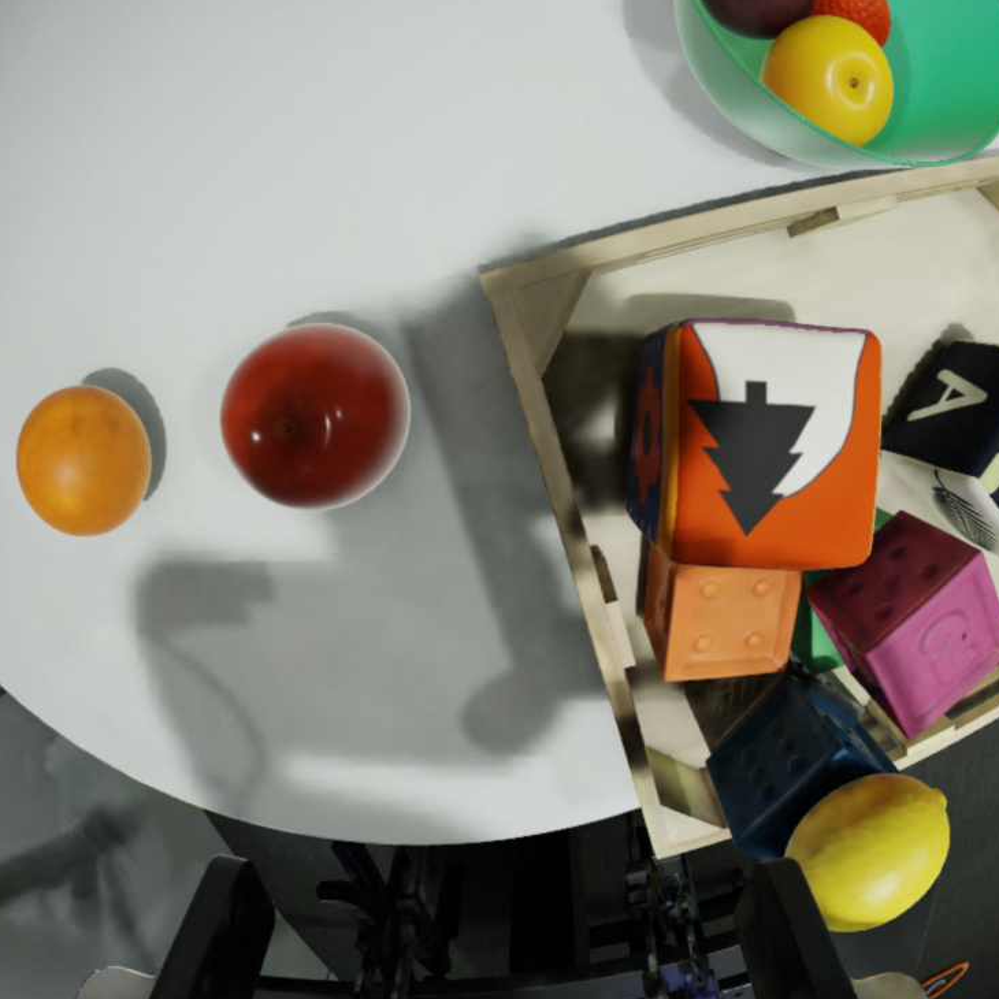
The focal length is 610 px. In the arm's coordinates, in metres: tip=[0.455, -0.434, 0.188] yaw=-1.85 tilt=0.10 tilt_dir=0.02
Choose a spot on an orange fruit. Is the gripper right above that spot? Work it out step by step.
Orange fruit: pixel (107, 467)
Spot straight below the gripper: (521, 542)
Error right in the picture ≈ -0.178 m
Error up in the picture ≈ 0.044 m
Picture right, in the arm's axes = (cos(yaw), sin(yaw)) = (cos(-1.85), sin(-1.85)) = (-0.276, -0.961)
Picture up, in the arm's axes = (-sin(yaw), cos(yaw)) = (0.961, -0.276)
Move = error right × picture right + error up × picture up = -0.178 × (-0.276, -0.961) + 0.044 × (0.961, -0.276) = (0.091, 0.159) m
Goal = tip + move = (0.455, -0.434) + (0.091, 0.159) = (0.546, -0.275) m
Length of the move = √(0.091² + 0.159²) = 0.183 m
Lined up (within 0.02 m)? 0.183 ≥ 0.02, so no
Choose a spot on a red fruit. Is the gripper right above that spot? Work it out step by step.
Red fruit: pixel (293, 445)
Spot straight below the gripper: (521, 542)
Error right in the picture ≈ -0.079 m
Error up in the picture ≈ 0.057 m
Picture right, in the arm's axes = (cos(yaw), sin(yaw)) = (cos(-1.85), sin(-1.85)) = (-0.276, -0.961)
Picture up, in the arm's axes = (-sin(yaw), cos(yaw)) = (0.961, -0.276)
Move = error right × picture right + error up × picture up = -0.079 × (-0.276, -0.961) + 0.057 × (0.961, -0.276) = (0.077, 0.060) m
Goal = tip + move = (0.455, -0.434) + (0.077, 0.060) = (0.532, -0.374) m
Length of the move = √(0.077² + 0.060²) = 0.098 m
Lined up (within 0.02 m)? 0.098 ≥ 0.02, so no
